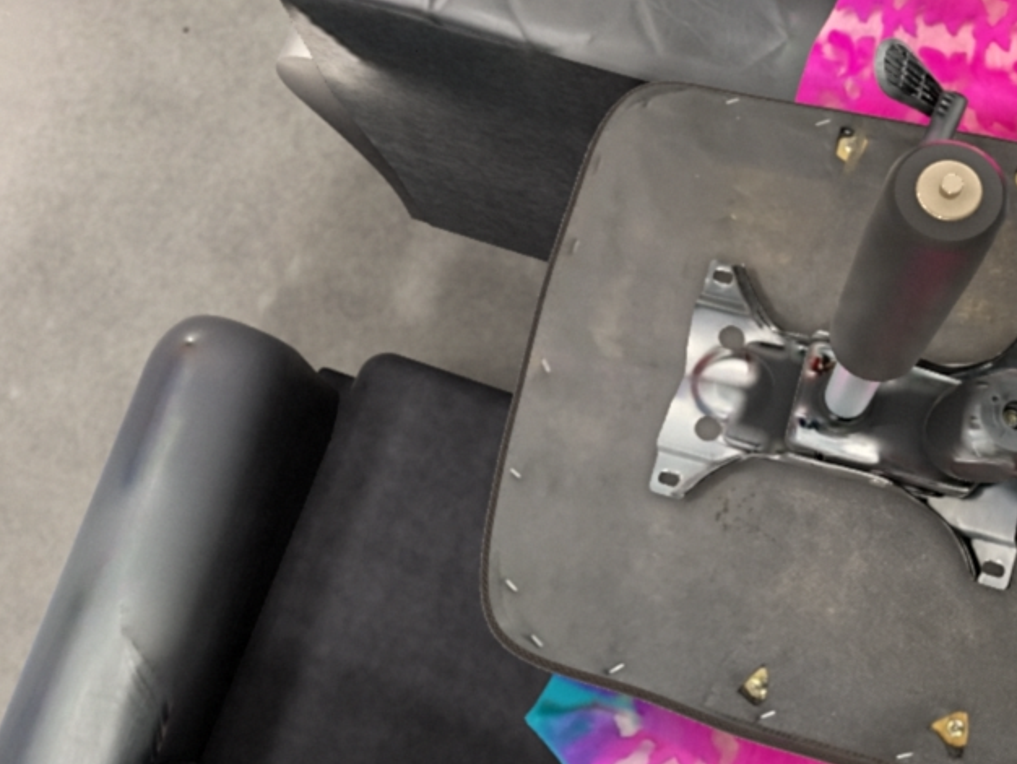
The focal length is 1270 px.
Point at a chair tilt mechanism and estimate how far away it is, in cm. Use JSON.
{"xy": [855, 395], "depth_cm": 74.9}
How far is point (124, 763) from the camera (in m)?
1.13
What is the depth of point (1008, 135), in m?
0.96
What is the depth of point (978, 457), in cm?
74.2
